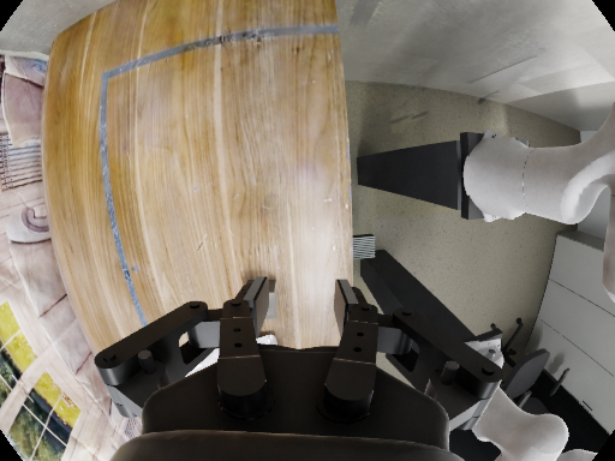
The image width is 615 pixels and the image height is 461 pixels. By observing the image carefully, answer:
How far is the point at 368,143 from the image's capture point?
3.972 ft

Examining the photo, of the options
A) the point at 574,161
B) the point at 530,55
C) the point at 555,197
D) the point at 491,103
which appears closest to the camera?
the point at 574,161

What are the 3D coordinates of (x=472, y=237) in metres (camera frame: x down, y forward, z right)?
(0.042, 1.366, 1.049)

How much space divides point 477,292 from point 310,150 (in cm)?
170.0

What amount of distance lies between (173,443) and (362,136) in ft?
4.322

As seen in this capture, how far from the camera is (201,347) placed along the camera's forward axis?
100 mm

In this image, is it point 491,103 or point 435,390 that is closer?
point 435,390

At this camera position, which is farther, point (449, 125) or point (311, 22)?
point (449, 125)

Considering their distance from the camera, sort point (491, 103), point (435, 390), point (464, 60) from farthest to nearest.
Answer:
point (491, 103), point (464, 60), point (435, 390)

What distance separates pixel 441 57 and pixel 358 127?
0.553 m

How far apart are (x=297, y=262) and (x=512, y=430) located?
54.4cm

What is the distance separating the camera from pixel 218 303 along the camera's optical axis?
0.461 metres

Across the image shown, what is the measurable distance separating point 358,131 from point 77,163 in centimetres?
117.4

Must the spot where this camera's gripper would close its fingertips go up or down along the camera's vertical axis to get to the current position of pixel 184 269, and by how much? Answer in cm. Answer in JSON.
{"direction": "down", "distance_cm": 3.6}

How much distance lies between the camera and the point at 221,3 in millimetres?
324

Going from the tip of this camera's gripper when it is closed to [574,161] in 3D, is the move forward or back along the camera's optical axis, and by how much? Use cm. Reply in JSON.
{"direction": "forward", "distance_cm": 2.6}

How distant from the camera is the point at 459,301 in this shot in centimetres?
147.3

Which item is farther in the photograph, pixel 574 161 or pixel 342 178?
pixel 342 178

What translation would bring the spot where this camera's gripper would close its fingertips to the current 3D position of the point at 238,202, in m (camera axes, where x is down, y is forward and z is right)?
(-0.088, 0.270, -0.114)

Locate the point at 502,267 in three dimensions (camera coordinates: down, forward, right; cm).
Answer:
(26.6, 144.0, 141.9)

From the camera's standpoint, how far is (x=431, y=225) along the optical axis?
4.366 ft

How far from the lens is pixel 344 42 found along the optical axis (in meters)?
0.725

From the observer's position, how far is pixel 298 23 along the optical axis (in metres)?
0.347

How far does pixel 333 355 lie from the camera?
76 mm

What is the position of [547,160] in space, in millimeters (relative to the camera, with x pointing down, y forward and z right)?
(-96, 225, 329)

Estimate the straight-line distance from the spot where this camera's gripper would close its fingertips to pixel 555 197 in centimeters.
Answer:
34.6

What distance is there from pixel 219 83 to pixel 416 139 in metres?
1.149
